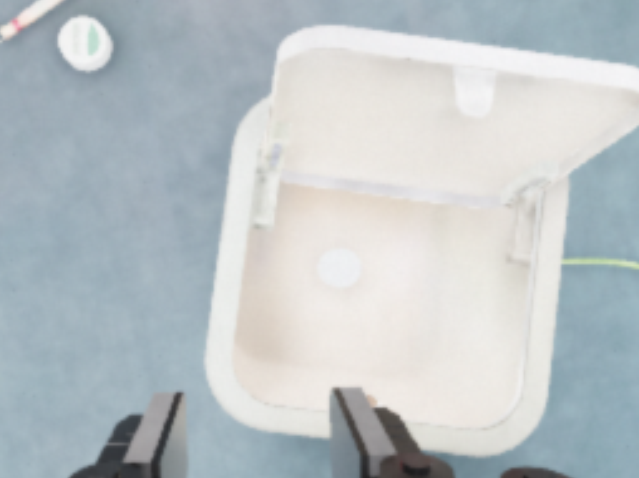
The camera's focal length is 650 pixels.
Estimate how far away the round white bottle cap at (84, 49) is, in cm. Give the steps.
Real size ≈ 3.3 cm
Edge pixels: (84, 17), (84, 70)
Apparent size = 70 − 17 = 53 px
Distance = focal length × real size / apparent size = 650 × 3.3 / 53 = 40.5 cm
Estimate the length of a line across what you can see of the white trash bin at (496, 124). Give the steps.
Real size ≈ 13.5 cm
Edge pixels: (224, 217), (560, 263)
Apparent size = √((560 − 224)² + (263 − 217)²) = 339 px
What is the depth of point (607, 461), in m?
0.419
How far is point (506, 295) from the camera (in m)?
0.304
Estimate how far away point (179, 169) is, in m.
0.419
